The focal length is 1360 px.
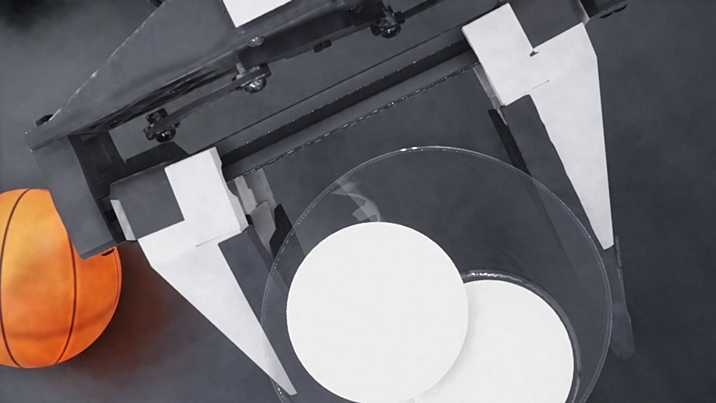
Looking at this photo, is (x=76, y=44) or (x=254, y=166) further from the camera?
(x=76, y=44)

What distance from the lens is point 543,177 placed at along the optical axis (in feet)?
1.064

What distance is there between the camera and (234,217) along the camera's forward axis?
12.70 inches

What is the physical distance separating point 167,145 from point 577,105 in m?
0.106

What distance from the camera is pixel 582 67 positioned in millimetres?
315

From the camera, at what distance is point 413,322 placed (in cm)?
27.7

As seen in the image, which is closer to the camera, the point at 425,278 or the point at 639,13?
the point at 425,278

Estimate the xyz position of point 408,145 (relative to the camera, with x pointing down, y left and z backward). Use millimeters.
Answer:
(-21, -19, -505)

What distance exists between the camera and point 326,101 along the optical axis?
0.330 metres

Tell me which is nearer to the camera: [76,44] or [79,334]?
[79,334]

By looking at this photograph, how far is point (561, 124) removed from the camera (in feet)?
1.050

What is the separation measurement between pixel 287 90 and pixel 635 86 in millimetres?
131

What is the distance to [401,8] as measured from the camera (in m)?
0.519

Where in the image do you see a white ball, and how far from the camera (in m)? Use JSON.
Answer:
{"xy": [349, 323], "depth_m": 0.277}

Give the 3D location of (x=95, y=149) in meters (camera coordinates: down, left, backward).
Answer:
(-0.014, 0.070, -0.364)

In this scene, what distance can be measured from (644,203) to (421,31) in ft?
0.350

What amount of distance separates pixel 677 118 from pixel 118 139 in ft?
0.699

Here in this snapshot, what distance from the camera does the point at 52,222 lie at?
47.1cm
